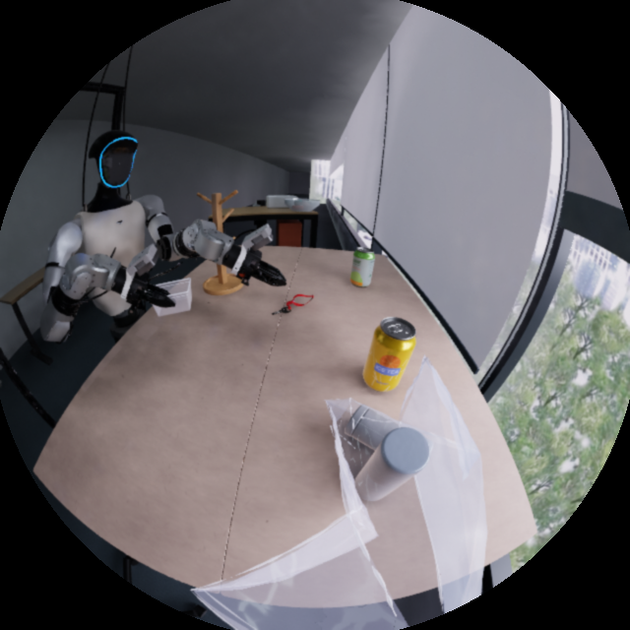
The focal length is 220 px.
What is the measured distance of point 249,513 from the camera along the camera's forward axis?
176 mm

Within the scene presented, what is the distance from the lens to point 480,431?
0.872 feet

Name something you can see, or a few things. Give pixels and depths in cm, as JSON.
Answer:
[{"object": "yellow drink can", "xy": [382, 375], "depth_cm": 31.9}, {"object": "translucent plastic box", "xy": [183, 299], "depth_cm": 40.2}, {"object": "grey cylinder", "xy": [401, 455], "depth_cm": 14.6}]

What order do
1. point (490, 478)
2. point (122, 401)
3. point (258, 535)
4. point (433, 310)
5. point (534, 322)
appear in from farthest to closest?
point (433, 310) → point (534, 322) → point (122, 401) → point (490, 478) → point (258, 535)

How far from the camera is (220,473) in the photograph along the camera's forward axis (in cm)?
21.3

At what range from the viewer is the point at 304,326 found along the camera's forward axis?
1.615 ft

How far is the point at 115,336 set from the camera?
494 millimetres

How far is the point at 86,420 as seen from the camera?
207 mm

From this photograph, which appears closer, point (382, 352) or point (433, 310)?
point (382, 352)

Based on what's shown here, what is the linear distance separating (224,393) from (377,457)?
0.842 ft

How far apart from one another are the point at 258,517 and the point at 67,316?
438 millimetres

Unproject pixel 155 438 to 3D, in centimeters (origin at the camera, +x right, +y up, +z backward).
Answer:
(-23.0, -17.8, -23.1)

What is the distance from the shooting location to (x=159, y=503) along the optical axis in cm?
15.6

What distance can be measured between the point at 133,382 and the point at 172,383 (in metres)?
0.089

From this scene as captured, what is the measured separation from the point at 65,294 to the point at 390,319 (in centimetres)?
55.3

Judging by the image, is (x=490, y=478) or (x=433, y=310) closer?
(x=490, y=478)

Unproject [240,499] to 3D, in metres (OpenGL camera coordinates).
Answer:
(-0.087, -0.215, -0.190)

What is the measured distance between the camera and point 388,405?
32.5cm
